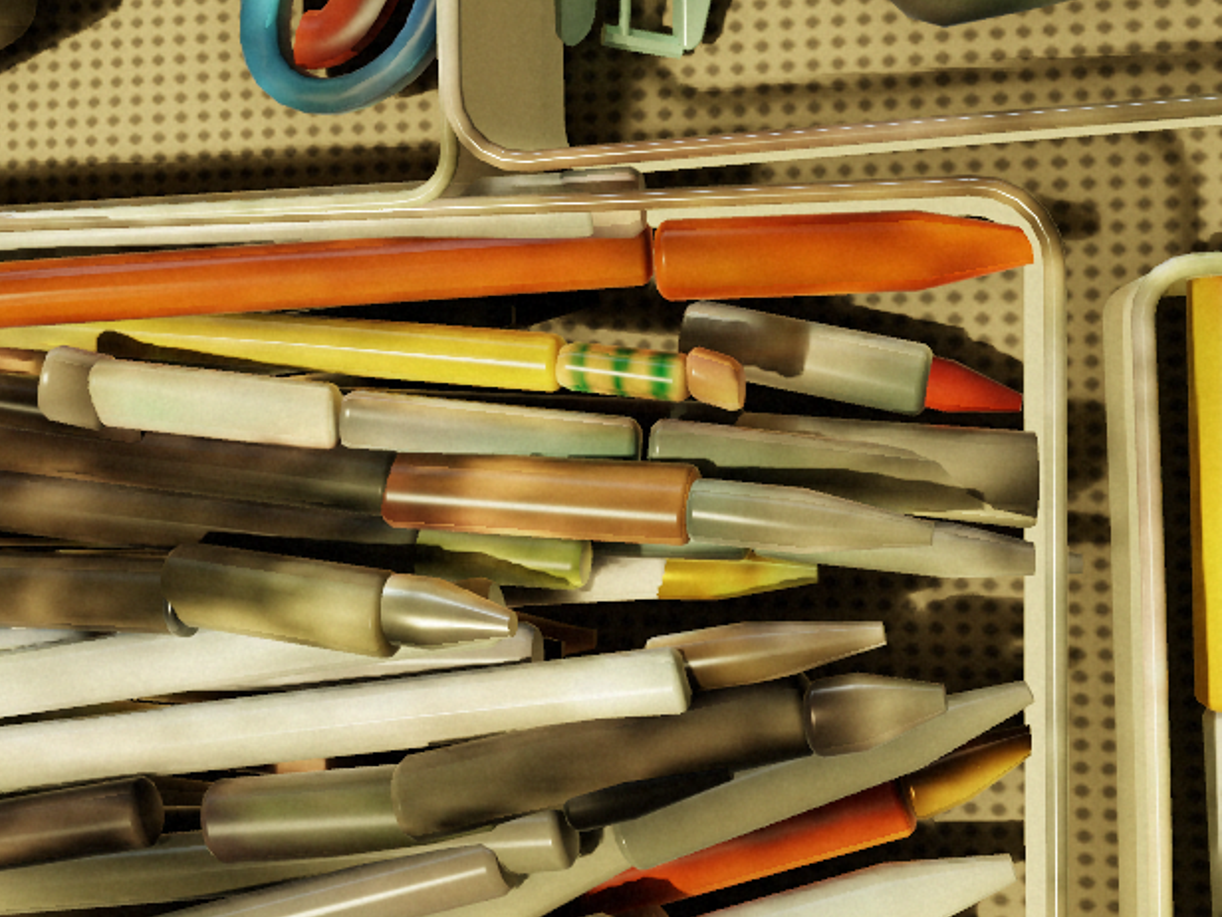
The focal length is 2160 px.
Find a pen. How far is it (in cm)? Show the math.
Location: (715, 725)
Edge pixels: (202, 834), (945, 696)
Apparent size = sqrt((945 - 202)^2 + (834 - 696)^2) = 756 px
Physical size ≈ 9.7 cm
Depth = focal length * physical size / apparent size = 2160 * 9.7 / 756 = 27.7 cm
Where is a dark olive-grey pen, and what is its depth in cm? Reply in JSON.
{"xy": [16, 600], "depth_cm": 29.6}
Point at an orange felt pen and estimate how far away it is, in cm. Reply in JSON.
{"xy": [766, 247], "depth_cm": 27.5}
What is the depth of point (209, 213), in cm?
28.1
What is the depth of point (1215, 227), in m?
0.286
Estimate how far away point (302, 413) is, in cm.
28.1
